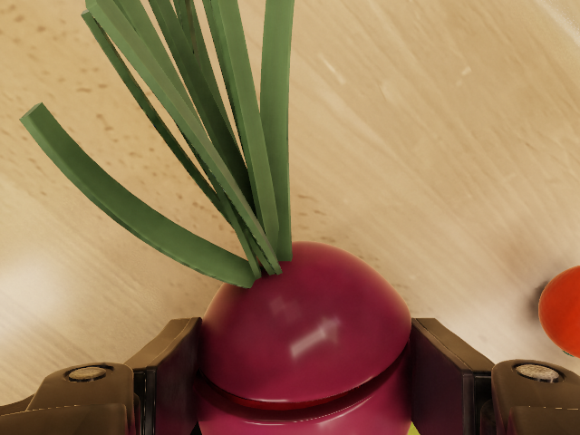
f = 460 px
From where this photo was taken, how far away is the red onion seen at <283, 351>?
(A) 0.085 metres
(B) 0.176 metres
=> (A)
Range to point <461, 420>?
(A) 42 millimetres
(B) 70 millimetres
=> (B)
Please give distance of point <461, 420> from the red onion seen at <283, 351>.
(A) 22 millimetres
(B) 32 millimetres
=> (B)
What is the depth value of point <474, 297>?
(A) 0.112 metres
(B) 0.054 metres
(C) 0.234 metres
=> (C)
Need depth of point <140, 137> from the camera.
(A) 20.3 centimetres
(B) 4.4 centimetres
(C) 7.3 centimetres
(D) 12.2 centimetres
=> (A)
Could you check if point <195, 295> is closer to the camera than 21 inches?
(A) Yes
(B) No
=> (A)
